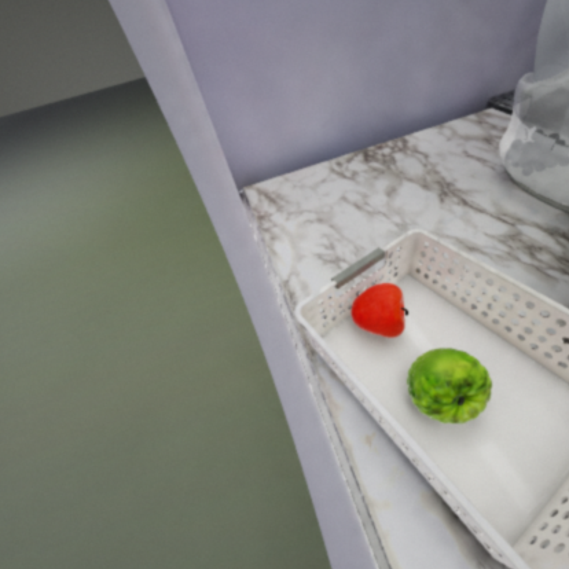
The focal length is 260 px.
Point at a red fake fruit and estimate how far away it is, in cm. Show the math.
Pixel: (374, 308)
Endpoints: (375, 333), (385, 283)
Apparent span = sqrt((385 - 375)^2 + (333 - 283)^2) = 51 px
Real span: about 6.1 cm
Distance from the camera = focal length * real span / apparent span = 260 * 6.1 / 51 = 31.1 cm
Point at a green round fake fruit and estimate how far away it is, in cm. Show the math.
Pixel: (447, 380)
Endpoints: (449, 347), (449, 423)
Apparent span = 423 - 347 = 76 px
Real span: about 7.2 cm
Distance from the camera = focal length * real span / apparent span = 260 * 7.2 / 76 = 24.6 cm
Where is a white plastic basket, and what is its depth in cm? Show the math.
Pixel: (473, 469)
Endpoints: (423, 476), (563, 305)
Apparent span = sqrt((563 - 423)^2 + (476 - 305)^2) = 221 px
Real span: about 21.4 cm
Distance from the camera = focal length * real span / apparent span = 260 * 21.4 / 221 = 25.2 cm
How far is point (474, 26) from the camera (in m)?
0.60
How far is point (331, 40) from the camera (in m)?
0.53
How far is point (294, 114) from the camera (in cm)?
60.6
